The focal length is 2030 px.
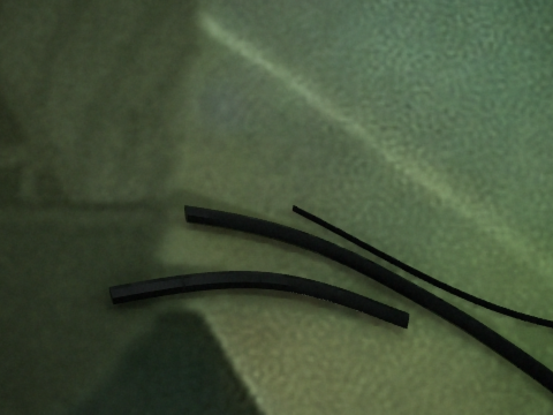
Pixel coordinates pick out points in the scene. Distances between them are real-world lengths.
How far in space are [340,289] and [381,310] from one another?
12 millimetres

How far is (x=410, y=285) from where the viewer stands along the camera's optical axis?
0.55 meters

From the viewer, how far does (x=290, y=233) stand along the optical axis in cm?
55.0

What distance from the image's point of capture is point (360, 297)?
0.54m

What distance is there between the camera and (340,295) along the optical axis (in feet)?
1.78

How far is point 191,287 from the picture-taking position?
54.2cm

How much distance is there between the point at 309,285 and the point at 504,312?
53 millimetres

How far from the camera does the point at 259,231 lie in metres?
0.55

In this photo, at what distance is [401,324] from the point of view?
1.777ft

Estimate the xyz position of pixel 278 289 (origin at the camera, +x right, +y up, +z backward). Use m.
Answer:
(0.000, -0.022, -0.544)

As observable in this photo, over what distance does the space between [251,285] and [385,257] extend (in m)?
0.04

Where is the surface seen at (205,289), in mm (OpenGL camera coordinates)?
(-19, -22, -543)

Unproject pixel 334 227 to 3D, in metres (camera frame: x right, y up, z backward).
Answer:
(0.016, -0.006, -0.554)

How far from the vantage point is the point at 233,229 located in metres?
0.55

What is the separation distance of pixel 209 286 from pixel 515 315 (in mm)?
83

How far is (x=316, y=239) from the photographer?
0.55 m

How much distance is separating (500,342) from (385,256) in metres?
0.04

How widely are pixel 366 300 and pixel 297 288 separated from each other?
0.74 inches
